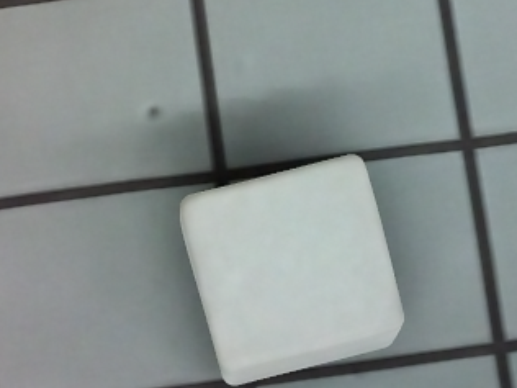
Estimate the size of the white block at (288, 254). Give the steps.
True size ≈ 3.6 cm
Edge pixels: (268, 175), (316, 364)
Apparent size = √((316 - 268)² + (364 - 175)²) = 195 px
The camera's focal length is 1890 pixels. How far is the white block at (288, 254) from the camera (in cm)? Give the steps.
Distance = focal length × true size / apparent size = 1890 × 3.6 / 195 = 34.9 cm
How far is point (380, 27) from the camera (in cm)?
36.4
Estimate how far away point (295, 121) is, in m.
0.359
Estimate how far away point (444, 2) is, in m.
0.365
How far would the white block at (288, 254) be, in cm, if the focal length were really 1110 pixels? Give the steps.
Distance = focal length × true size / apparent size = 1110 × 3.6 / 195 = 20.5 cm
